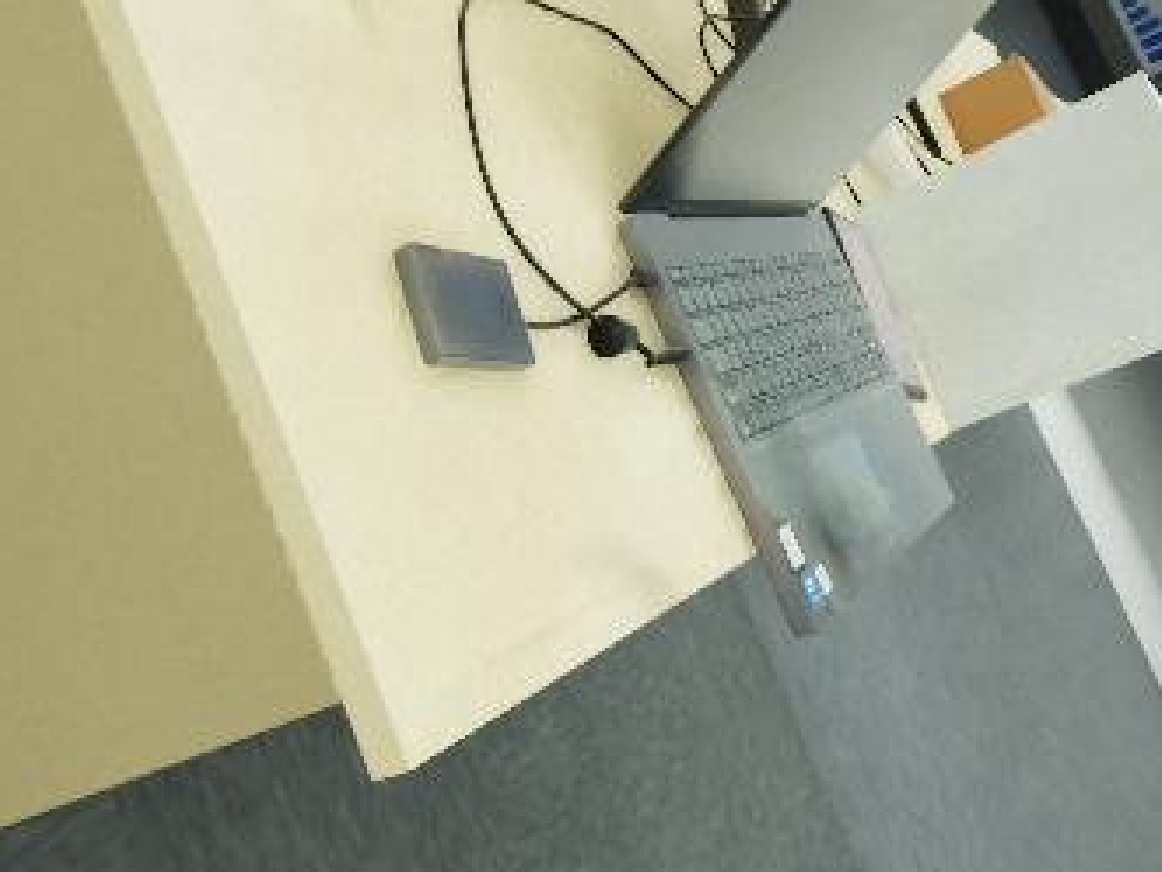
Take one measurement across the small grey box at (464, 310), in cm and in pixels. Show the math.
Physical size ≈ 5.2 cm
Endpoints: (447, 249), (482, 370)
Size in the image = √((482 − 447)² + (370 − 249)²) = 126 px
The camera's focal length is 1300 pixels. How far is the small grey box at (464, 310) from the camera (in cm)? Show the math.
Distance from the camera = focal length × physical size / size in the image = 1300 × 5.2 / 126 = 53.7 cm
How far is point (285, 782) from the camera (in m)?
1.331
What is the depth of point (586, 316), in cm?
61.4
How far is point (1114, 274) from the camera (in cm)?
103.1
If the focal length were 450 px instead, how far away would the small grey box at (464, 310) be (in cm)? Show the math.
Distance from the camera = focal length × physical size / size in the image = 450 × 5.2 / 126 = 18.6 cm
